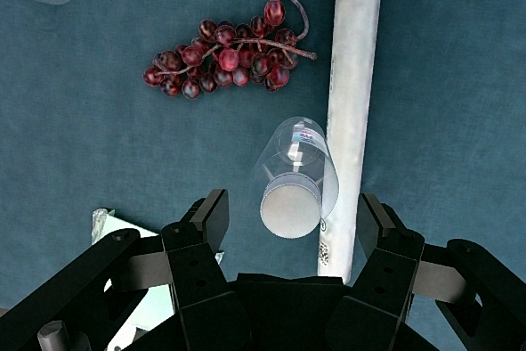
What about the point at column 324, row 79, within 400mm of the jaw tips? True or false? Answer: true
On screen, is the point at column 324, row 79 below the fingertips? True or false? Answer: false
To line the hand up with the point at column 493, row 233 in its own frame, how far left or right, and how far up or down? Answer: right 23.6cm, then down 11.5cm
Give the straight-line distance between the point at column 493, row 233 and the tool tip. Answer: 31.6cm
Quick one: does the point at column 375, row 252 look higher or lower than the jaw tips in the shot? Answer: lower
